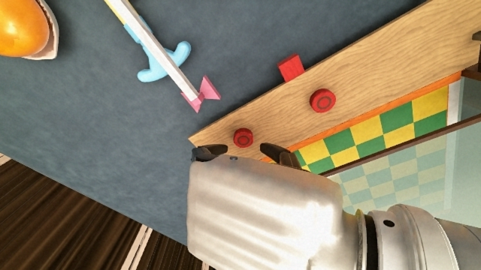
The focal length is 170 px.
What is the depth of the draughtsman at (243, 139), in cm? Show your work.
True size ≈ 2.7 cm
Edges: (243, 127), (243, 147)
Size in the image = 147 − 127 = 20 px
Distance from the camera = focal length × true size / size in the image = 170 × 2.7 / 20 = 23.0 cm
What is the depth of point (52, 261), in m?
0.535
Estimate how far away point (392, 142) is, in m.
0.239
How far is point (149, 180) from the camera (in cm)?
34.6
